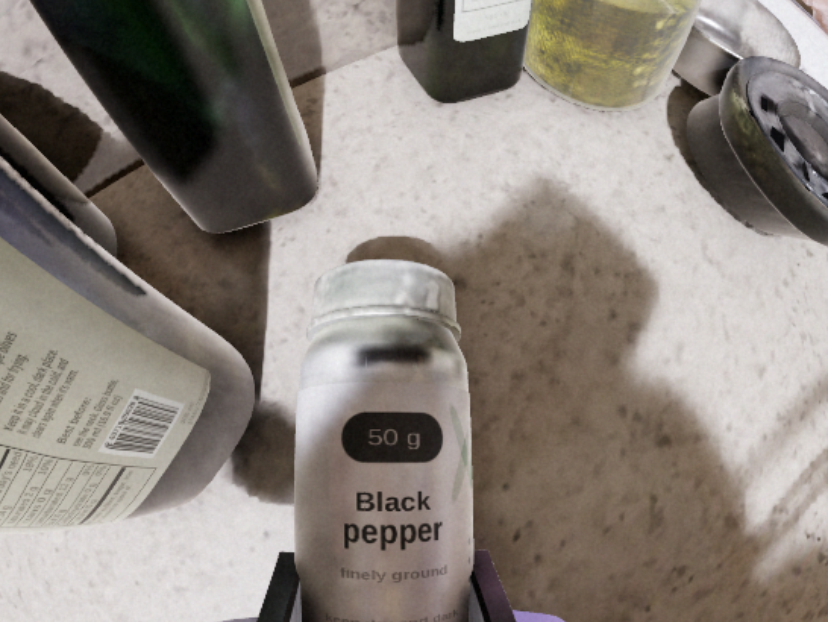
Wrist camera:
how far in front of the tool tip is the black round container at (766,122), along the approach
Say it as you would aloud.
thirty-one millimetres
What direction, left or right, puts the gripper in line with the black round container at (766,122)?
right
